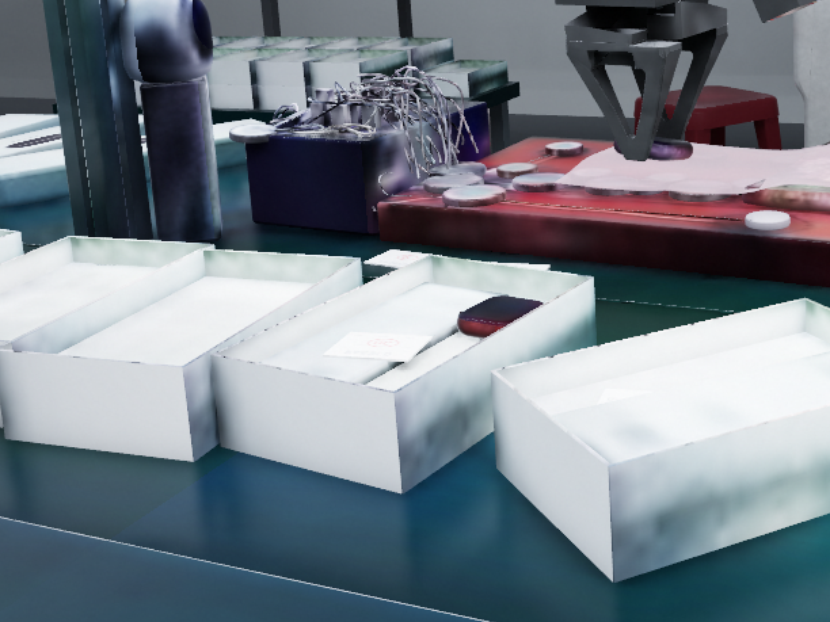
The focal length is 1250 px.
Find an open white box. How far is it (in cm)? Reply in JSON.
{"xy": [171, 390], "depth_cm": 59.7}
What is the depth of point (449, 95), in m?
2.529
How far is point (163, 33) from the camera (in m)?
0.942
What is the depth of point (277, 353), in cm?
64.5
